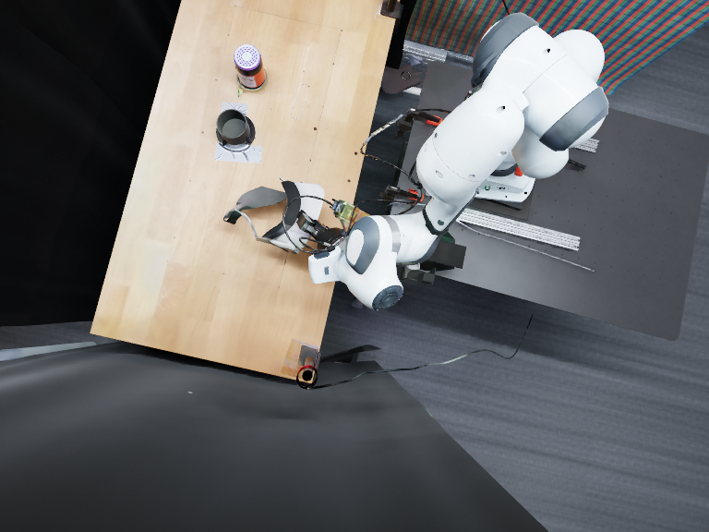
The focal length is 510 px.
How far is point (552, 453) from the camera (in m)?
2.259
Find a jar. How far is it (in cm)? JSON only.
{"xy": [252, 82], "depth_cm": 135.6}
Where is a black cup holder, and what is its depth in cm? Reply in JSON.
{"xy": [236, 134], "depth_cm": 139.5}
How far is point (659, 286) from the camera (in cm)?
147.7
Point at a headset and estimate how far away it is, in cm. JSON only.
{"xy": [260, 199], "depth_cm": 131.3}
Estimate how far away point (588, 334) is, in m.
2.318
